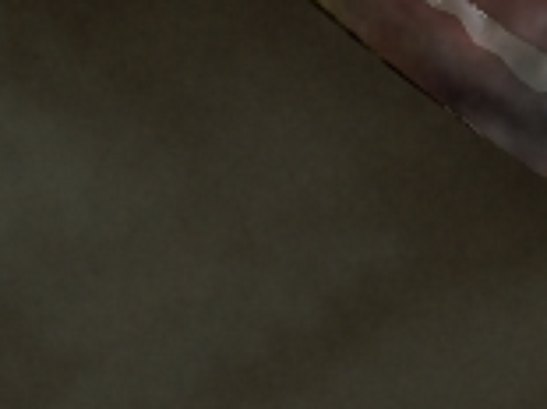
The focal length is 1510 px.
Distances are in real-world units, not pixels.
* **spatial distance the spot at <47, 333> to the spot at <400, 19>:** 110 mm
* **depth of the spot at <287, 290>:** 343 mm
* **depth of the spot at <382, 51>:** 310 mm
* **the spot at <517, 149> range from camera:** 294 mm
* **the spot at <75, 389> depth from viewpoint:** 338 mm
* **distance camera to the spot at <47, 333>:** 345 mm
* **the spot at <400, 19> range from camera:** 304 mm
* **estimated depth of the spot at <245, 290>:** 344 mm
